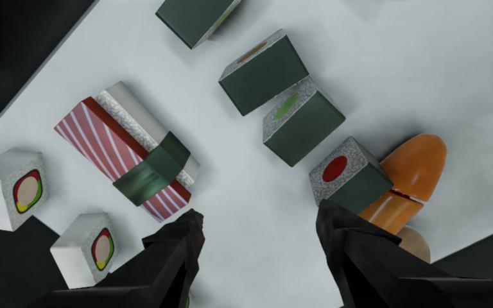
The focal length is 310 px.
For alignment with the sushi slice at pixel (280, 127), the direction of travel is right.
My fingers reach the spot at pixel (18, 157) once I move 150 mm to the left, 4 mm up and 65 mm forward.
The side offset from the fingertips to the spot at pixel (52, 44) works out to 120 mm to the left.
The straight-line distance between the gripper tips and the spot at pixel (461, 198) is 153 mm.
